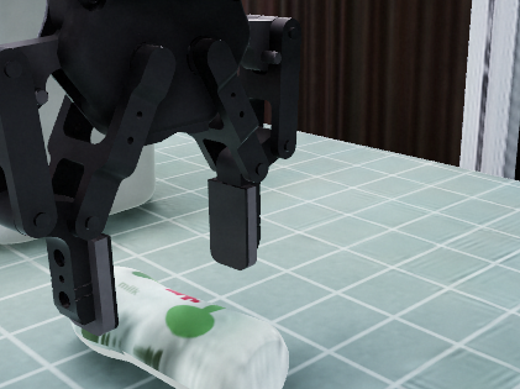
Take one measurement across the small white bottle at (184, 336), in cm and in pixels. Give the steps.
Real size: about 3.5 cm
Endpoints: (163, 381), (203, 300)
Size in the image = sqrt((203 - 163)^2 + (381 - 300)^2) = 90 px
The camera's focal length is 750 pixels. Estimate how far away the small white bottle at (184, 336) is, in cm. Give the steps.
Distance from the camera = focal length * real size / size in the image = 750 * 3.5 / 90 = 29.2 cm
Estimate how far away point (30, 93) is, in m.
0.223
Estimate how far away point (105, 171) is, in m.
0.248
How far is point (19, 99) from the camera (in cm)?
22.0
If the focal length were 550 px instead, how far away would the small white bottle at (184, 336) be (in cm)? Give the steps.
Distance from the camera = focal length * real size / size in the image = 550 * 3.5 / 90 = 21.4 cm
